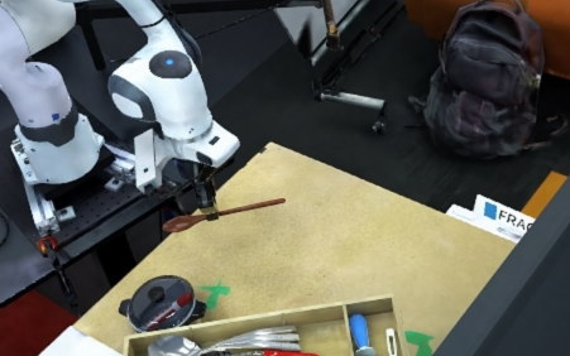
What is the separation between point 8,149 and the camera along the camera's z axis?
2016 millimetres

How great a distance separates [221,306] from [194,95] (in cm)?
43.5

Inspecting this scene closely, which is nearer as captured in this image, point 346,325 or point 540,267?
point 540,267

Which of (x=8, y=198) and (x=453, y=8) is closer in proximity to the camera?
(x=8, y=198)

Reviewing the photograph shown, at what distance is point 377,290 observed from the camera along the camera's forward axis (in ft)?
5.499

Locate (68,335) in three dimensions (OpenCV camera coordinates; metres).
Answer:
(-0.399, 0.291, 1.707)

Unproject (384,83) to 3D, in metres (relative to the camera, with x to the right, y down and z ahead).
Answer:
(0.359, -0.338, 3.295)

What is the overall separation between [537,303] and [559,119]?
8.061ft

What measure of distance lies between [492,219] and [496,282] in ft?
5.016

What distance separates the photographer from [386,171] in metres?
2.964

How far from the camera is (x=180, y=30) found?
5.147 feet

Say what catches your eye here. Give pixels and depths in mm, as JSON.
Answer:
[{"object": "silver serving utensil", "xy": [285, 338], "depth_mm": 1465}, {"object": "brown wooden spoon", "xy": [188, 224], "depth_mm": 1700}, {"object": "transparent pot lid", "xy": [164, 303], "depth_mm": 1622}]

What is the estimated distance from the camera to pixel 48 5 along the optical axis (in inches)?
66.95

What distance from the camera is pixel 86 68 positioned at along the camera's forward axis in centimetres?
234.4

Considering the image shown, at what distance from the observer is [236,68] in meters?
3.503

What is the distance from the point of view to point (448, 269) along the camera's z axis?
168.7cm

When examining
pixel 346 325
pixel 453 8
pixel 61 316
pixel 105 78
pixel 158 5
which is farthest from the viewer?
pixel 453 8

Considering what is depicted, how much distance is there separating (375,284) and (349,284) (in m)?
0.049
